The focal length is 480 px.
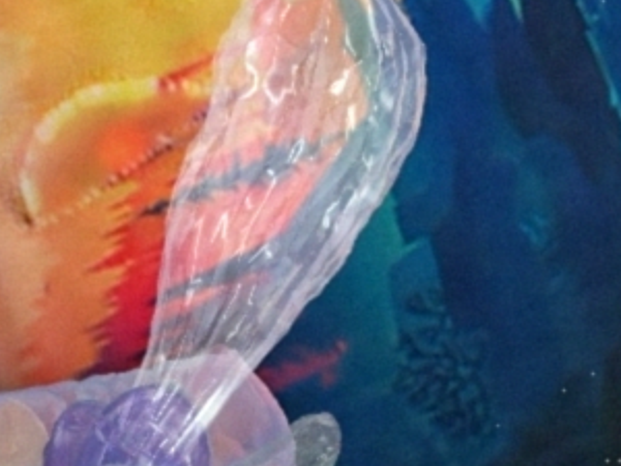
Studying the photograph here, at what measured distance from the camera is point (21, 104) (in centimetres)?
20.1

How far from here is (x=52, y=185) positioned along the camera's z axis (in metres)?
0.208

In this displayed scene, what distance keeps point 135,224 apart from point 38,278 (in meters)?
0.055

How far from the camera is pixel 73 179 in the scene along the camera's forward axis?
0.690 feet

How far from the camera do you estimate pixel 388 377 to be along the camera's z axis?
0.255 metres

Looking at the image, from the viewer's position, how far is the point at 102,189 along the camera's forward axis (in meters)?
0.214

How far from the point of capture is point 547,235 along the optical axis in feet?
0.874

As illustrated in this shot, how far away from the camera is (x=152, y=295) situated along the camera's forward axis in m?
0.225

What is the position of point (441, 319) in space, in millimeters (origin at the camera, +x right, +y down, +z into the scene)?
(57, 40, 259)

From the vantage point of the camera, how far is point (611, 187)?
10.68 inches

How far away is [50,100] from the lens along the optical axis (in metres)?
0.204

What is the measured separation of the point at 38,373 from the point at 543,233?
25.6 cm

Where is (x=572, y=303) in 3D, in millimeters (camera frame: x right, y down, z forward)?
(119, 32, 272)

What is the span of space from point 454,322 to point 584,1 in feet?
0.549

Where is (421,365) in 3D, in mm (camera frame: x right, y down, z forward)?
(47, 63, 259)

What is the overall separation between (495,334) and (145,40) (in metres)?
0.223
